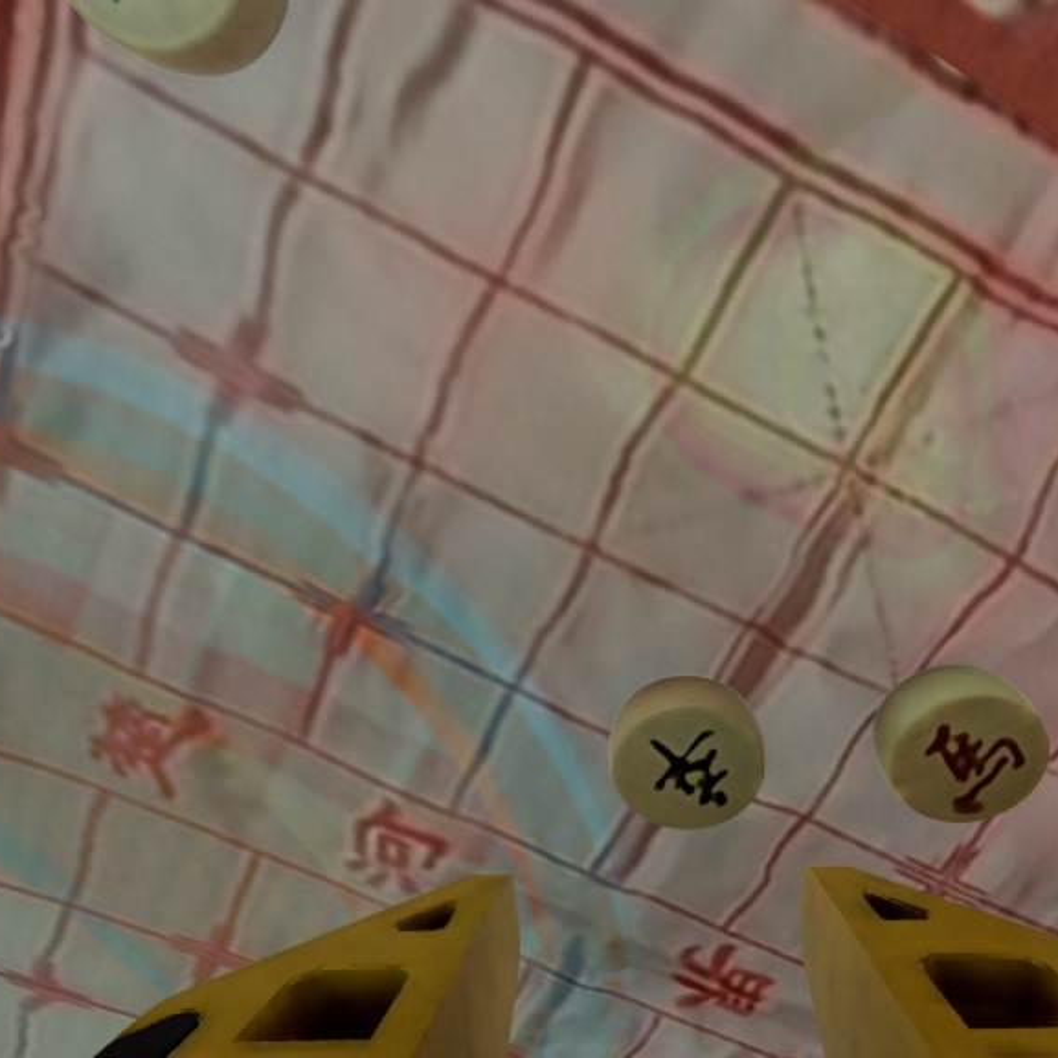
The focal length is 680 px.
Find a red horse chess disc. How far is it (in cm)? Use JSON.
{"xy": [978, 730], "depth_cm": 10.9}
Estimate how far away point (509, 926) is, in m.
0.083
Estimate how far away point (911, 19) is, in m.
0.087
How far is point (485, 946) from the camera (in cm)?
7.3
